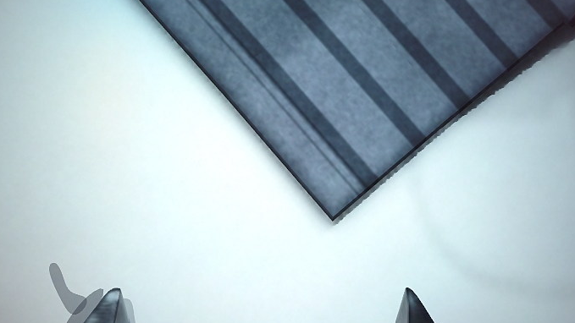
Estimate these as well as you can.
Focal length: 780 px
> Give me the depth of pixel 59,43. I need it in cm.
32.8 centimetres
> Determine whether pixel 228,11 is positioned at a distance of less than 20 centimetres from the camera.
no
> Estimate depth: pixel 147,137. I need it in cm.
32.2 centimetres
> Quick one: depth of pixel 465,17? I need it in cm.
32.5 centimetres
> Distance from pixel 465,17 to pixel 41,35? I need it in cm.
17.7 centimetres
